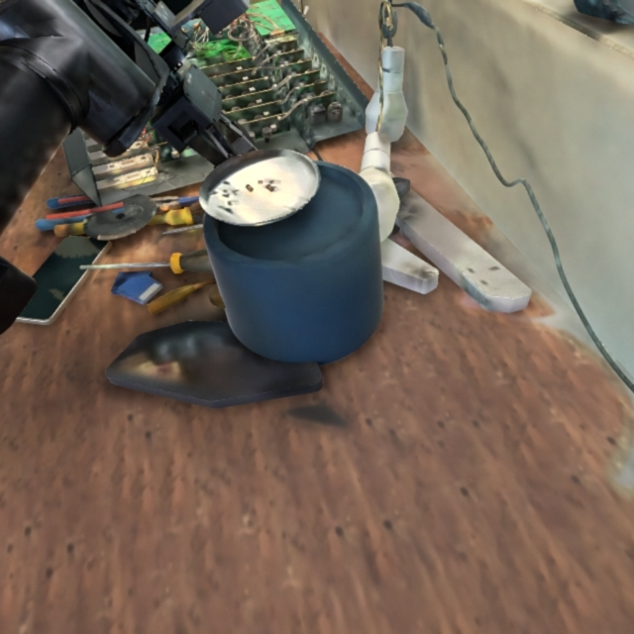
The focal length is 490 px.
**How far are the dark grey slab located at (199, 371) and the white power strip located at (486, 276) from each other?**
approx. 324 mm

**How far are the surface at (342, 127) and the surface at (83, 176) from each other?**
approx. 399 mm

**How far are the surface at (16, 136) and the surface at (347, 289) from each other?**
approx. 282 mm

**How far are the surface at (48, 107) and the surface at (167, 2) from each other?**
approx. 1120 mm

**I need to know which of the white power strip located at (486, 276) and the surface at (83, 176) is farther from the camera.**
the surface at (83, 176)

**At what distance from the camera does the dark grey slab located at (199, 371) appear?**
approx. 503 mm

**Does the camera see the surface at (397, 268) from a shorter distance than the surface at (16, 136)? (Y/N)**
N

